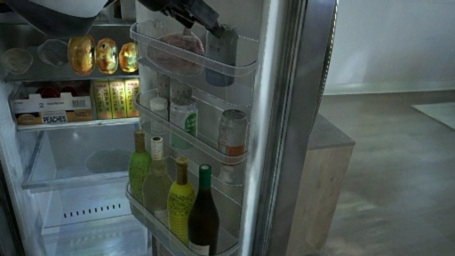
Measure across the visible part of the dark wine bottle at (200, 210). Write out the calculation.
True size ~ 6.2 cm
Edge pixels: (190, 210), (217, 210)
Apparent size = 217 - 190 = 27 px
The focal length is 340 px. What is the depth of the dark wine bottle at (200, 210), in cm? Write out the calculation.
Distance = focal length * true size / apparent size = 340 * 6.2 / 27 = 78.1 cm
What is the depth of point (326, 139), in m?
1.463
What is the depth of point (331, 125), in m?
1.589
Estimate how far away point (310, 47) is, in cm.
62.7
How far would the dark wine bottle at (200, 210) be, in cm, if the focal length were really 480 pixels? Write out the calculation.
Distance = focal length * true size / apparent size = 480 * 6.2 / 27 = 110.2 cm
